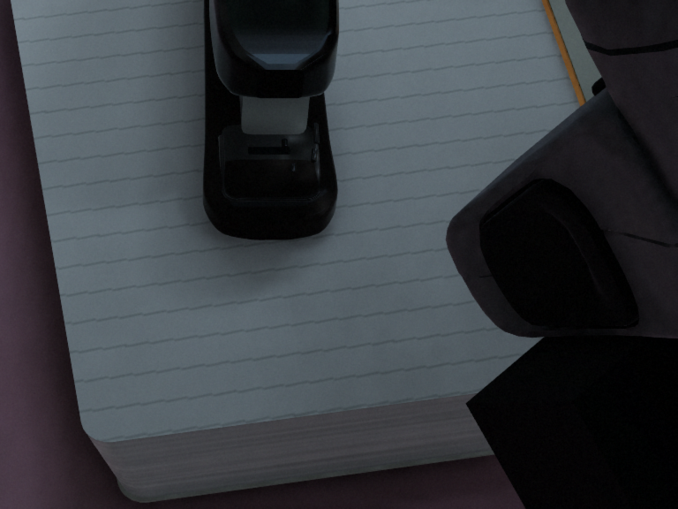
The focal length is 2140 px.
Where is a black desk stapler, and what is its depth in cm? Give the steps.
Pixel: (252, 170)
Edges: (204, 120), (327, 120)
Size in the image = 327 - 204 = 123 px
True size ≈ 2.9 cm
Distance from the camera = focal length · true size / size in the image = 2140 · 2.9 / 123 = 50.5 cm
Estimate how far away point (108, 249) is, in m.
0.49
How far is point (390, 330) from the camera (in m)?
0.48
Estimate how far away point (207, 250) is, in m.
0.49
